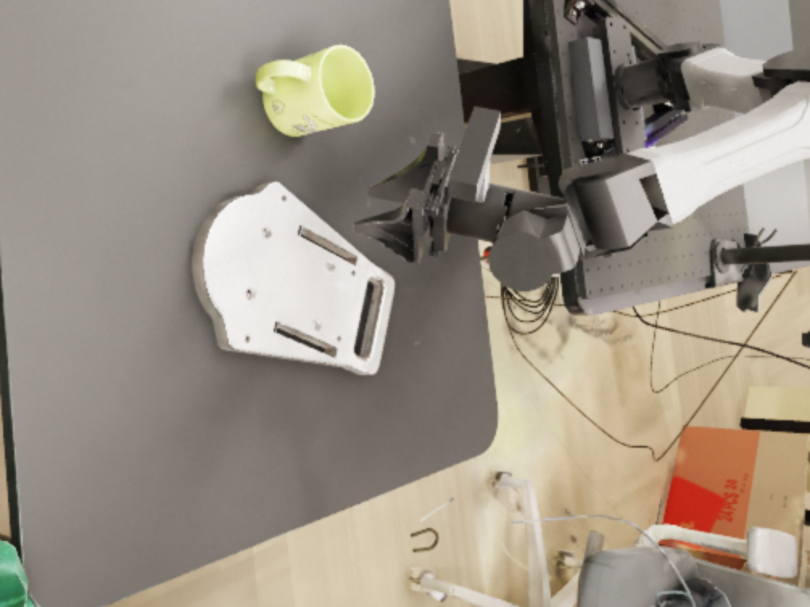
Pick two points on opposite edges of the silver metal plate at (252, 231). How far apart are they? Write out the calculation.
True span ≈ 17.3 cm
Edges: (277, 357), (305, 204)
Span in pixels = √((305 - 277)² + (357 - 204)²) = 156 px
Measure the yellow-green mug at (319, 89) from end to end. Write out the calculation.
True span ≈ 12.5 cm
Edges: (264, 105), (371, 76)
Span in pixels = √((371 - 264)² + (105 - 76)²) = 111 px
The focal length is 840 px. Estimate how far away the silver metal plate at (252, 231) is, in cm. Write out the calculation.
Distance from the camera = focal length × true span / span in pixels = 840 × 17.3 / 156 = 93.2 cm
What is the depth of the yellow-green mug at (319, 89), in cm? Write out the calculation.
Distance from the camera = focal length × true span / span in pixels = 840 × 12.5 / 111 = 94.6 cm
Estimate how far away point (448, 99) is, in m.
1.20
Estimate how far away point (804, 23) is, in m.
1.95
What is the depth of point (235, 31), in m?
0.94
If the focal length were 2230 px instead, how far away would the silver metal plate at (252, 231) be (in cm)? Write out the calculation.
Distance from the camera = focal length × true span / span in pixels = 2230 × 17.3 / 156 = 247.3 cm
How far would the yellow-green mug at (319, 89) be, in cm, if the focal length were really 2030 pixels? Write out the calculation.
Distance from the camera = focal length × true span / span in pixels = 2030 × 12.5 / 111 = 228.6 cm
